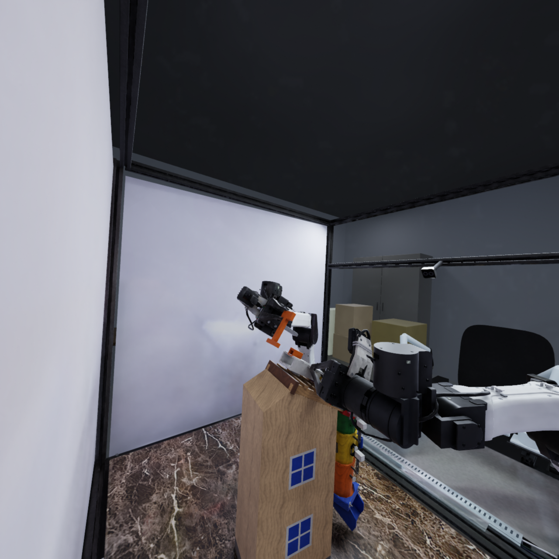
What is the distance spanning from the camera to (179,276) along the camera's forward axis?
890mm

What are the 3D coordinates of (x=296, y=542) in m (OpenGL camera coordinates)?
(0.033, -0.505, -0.430)

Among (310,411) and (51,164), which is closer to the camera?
(51,164)

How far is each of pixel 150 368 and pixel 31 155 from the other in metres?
0.914

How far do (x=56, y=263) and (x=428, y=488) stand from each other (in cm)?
100.6

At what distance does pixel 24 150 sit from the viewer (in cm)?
9.3

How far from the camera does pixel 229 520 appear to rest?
1.801ft

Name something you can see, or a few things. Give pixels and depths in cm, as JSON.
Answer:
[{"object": "trough", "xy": [295, 362], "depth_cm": 46.5}, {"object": "blue chute", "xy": [349, 515], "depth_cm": 51.8}, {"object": "orange h-shaped bar", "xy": [287, 317], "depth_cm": 48.2}]

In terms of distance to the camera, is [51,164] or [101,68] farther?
[101,68]

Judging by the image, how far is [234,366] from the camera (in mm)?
1030

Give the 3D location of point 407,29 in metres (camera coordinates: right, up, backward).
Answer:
(0.744, 1.458, -1.304)

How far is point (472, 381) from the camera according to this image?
1.626 meters

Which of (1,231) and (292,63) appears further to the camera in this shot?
(292,63)

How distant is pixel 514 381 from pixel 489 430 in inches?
69.55

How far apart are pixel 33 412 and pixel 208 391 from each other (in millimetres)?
946

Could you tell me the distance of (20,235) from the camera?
0.311ft

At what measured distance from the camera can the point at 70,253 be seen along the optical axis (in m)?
0.189

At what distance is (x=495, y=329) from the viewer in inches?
62.45
